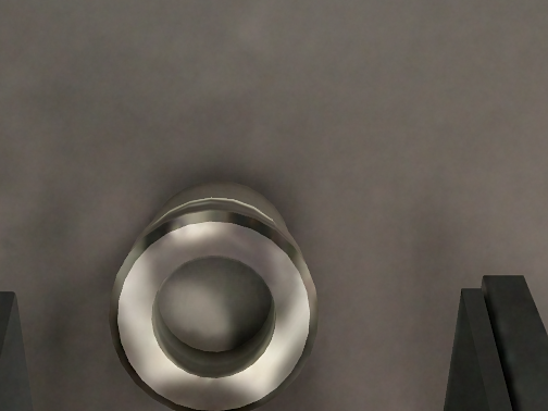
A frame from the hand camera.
<question>How far does the camera sit from the metal socket located at [212, 249]? In inches, please. A rough figure will do.</question>
<answer>Close to 5 in.</answer>
<question>What's the straight distance from the surface at [463, 320] over to the surface at [334, 236]? In inches, please. A rough figure will do.</question>
<answer>It comes to 2 in.</answer>
<question>How far is the surface at [107, 137] from the metal socket located at [212, 249]? In inches, please. A rough figure will do.</question>
<answer>About 2 in.</answer>
<question>Depth estimate for the surface at [107, 137], please. In inches, please. A rough figure will do.</question>
<answer>It's roughly 6 in from the lens.</answer>
